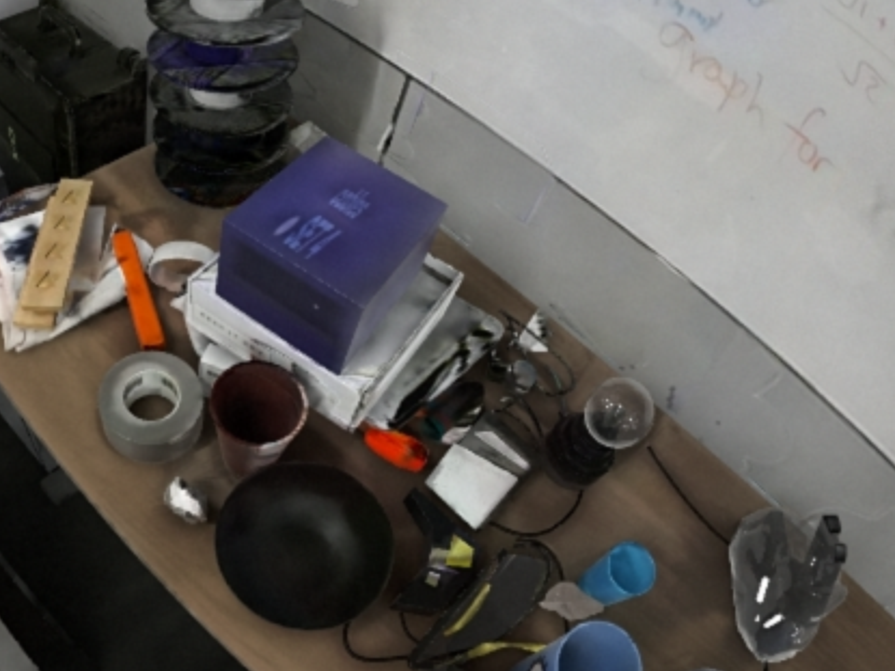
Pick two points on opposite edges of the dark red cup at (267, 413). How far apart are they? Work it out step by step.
Physical span ≈ 9.2 cm
Endpoints: (215, 428), (308, 403)
Span in pixels = √((308 - 215)² + (428 - 403)²) = 96 px
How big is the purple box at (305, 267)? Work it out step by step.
Physical span ≈ 19.9 cm
Endpoints: (266, 327), (375, 164)
Span in pixels = √((375 - 266)² + (327 - 164)²) = 196 px
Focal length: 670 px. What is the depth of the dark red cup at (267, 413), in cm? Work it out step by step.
Distance = focal length × physical span / span in pixels = 670 × 9.2 / 96 = 64.2 cm
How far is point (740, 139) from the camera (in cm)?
65.1
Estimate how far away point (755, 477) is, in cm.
84.4
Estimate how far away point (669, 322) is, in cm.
83.5
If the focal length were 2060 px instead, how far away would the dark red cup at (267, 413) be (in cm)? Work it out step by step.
Distance = focal length × physical span / span in pixels = 2060 × 9.2 / 96 = 197.4 cm
